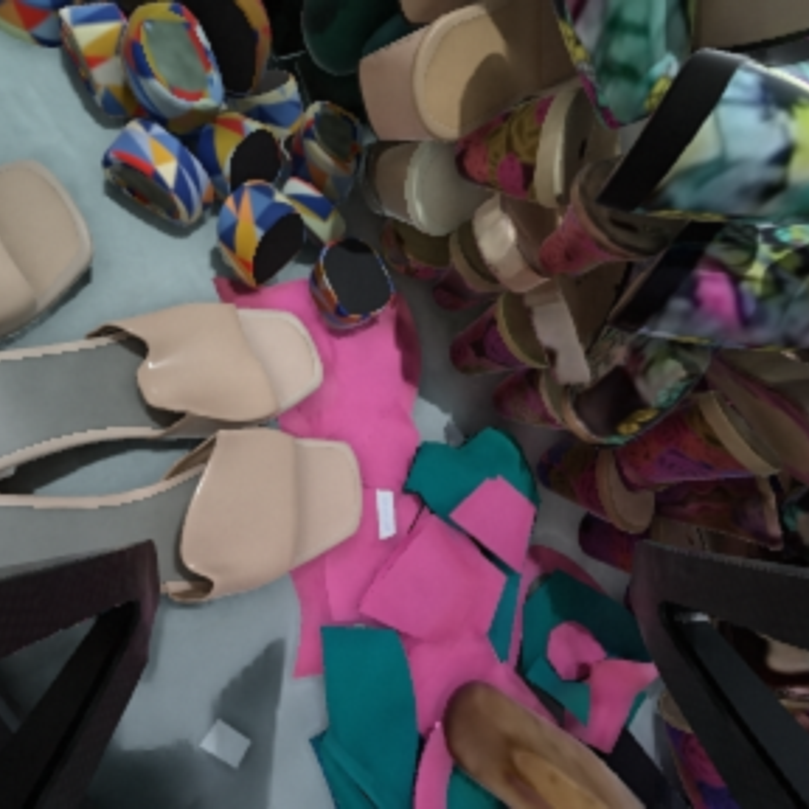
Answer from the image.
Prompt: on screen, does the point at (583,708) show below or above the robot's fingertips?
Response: In the photo, the point at (583,708) is below the robot's fingertips.

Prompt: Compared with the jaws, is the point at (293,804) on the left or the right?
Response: That's left.

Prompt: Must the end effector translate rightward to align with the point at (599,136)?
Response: yes

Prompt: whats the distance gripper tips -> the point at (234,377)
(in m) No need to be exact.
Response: roughly 0.21 m

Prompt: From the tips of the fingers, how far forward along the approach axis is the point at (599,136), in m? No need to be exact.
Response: I'd say 0.32 m.

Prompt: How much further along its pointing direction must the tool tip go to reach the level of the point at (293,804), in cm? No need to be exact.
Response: The point at (293,804) is 13 cm ahead.

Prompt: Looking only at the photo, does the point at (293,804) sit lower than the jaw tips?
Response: Yes.

